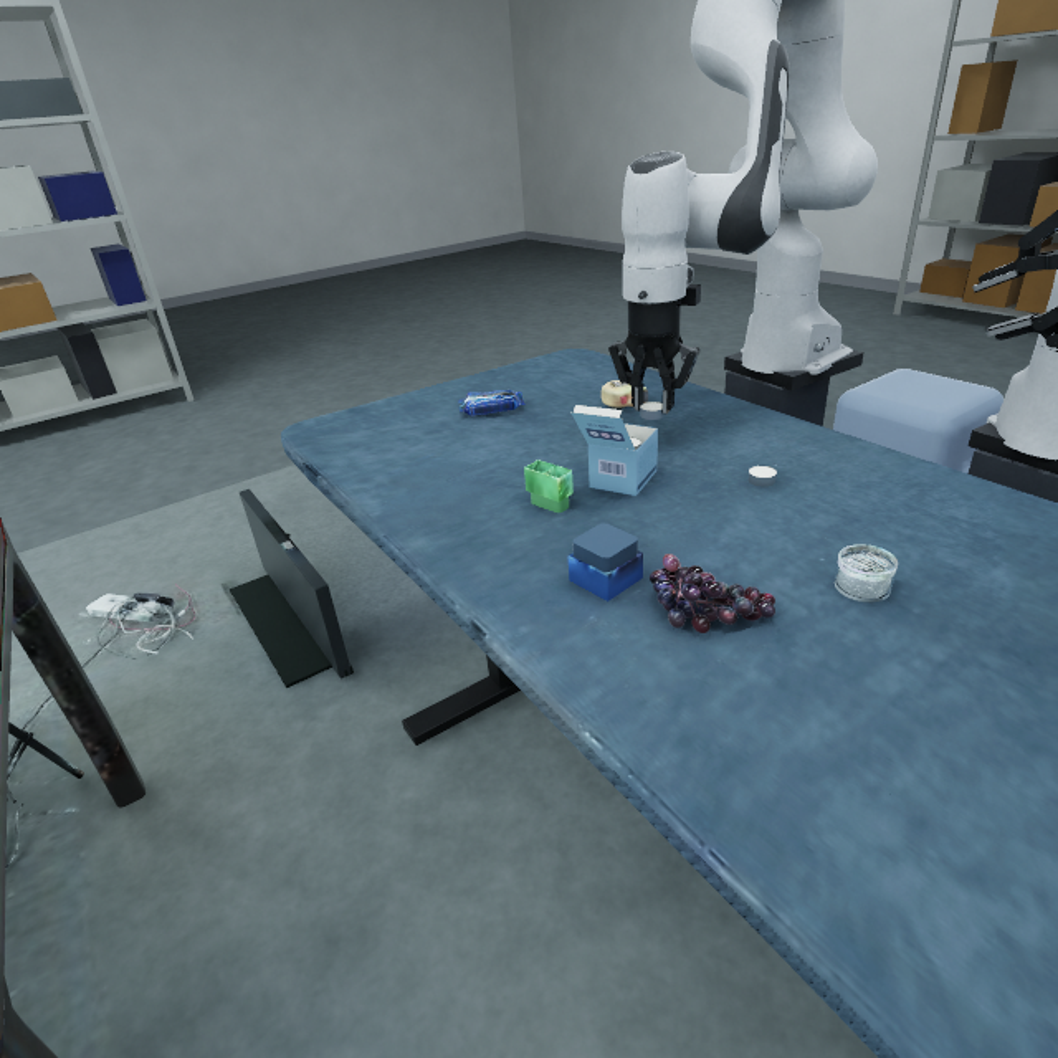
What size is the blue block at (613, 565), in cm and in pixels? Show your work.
Actual size ≈ 9.2 cm
Edge pixels: (573, 547), (642, 578)
Size in the image = √((642 - 573)² + (578 - 547)²) = 76 px
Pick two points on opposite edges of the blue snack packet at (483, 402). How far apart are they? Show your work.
Actual size ≈ 12.1 cm
Edge pixels: (459, 404), (523, 400)
Size in the image = √((523 - 459)² + (404 - 400)²) = 64 px
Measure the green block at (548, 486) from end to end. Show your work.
Actual size ≈ 6.8 cm
Edge pixels: (525, 479), (571, 493)
Size in the image = √((571 - 525)² + (493 - 479)²) = 48 px
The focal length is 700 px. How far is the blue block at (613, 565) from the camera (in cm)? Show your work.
Distance = focal length · actual size / size in the image = 700 · 9.2 / 76 = 84.7 cm
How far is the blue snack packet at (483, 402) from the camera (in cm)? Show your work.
Distance = focal length · actual size / size in the image = 700 · 12.1 / 64 = 132.3 cm
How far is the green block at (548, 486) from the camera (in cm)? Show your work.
Distance = focal length · actual size / size in the image = 700 · 6.8 / 48 = 99.2 cm
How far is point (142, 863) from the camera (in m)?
1.419
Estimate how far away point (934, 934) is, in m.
0.463
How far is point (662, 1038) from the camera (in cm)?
108.7
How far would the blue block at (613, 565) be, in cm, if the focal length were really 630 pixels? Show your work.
Distance = focal length · actual size / size in the image = 630 · 9.2 / 76 = 76.3 cm
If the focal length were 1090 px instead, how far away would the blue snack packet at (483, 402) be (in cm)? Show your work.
Distance = focal length · actual size / size in the image = 1090 · 12.1 / 64 = 206.1 cm
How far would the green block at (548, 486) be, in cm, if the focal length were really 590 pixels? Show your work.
Distance = focal length · actual size / size in the image = 590 · 6.8 / 48 = 83.6 cm
